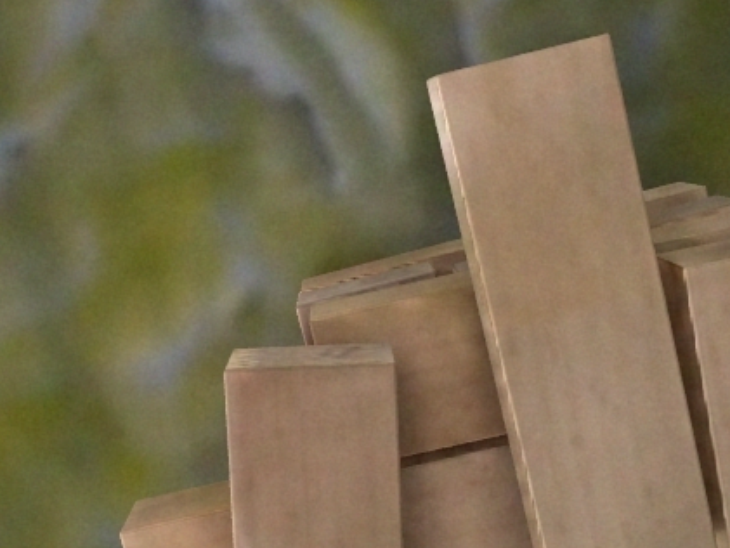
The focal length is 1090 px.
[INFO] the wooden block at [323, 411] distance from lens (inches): 6.0
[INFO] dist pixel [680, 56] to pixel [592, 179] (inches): 2.8
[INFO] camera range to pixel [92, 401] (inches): 8.4
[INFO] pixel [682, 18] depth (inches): 8.1
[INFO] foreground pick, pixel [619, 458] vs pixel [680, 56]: pixel [619, 458]
